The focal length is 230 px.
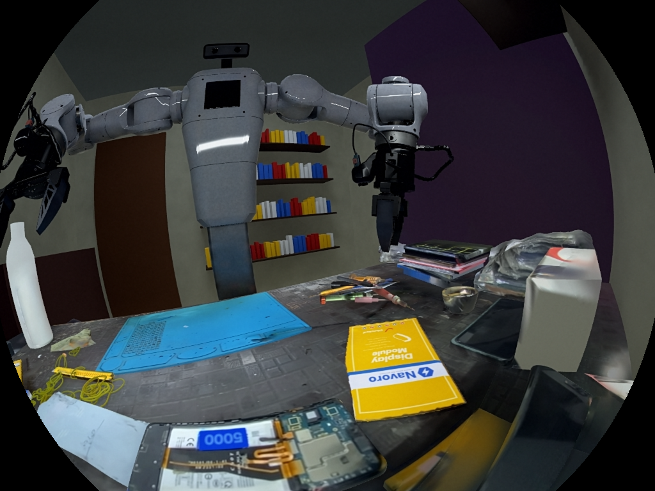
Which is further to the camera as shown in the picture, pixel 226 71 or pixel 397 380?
pixel 226 71

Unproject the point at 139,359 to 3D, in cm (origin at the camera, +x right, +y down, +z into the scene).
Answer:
(-24.8, 15.1, 20.7)

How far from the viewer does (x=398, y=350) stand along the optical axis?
216 mm

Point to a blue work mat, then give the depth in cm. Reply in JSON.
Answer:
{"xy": [237, 321], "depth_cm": 34.4}

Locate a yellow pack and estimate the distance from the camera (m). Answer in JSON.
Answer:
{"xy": [384, 375], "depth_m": 0.184}

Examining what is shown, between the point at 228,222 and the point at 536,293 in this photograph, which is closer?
the point at 536,293

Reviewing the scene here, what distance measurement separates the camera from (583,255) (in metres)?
0.15

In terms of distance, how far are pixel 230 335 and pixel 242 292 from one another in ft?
0.79

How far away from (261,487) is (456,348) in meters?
0.22

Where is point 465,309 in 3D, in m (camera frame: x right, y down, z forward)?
(0.198, 0.091, 0.283)

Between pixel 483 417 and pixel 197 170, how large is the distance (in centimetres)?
60.6

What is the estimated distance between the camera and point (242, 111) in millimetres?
456

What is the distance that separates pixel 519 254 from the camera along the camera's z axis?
290 millimetres

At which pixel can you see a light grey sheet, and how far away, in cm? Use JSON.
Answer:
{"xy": [139, 424], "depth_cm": 10.6}

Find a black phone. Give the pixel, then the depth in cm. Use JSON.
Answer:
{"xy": [537, 392], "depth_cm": 9.5}

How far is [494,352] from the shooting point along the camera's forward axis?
6.84 inches

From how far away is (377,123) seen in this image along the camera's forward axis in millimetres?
359

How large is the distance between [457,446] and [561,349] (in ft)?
0.45

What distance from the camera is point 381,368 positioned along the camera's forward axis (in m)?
0.19

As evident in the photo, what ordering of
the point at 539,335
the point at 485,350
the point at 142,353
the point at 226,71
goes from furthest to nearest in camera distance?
the point at 226,71 > the point at 142,353 > the point at 485,350 > the point at 539,335

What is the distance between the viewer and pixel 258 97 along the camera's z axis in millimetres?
475
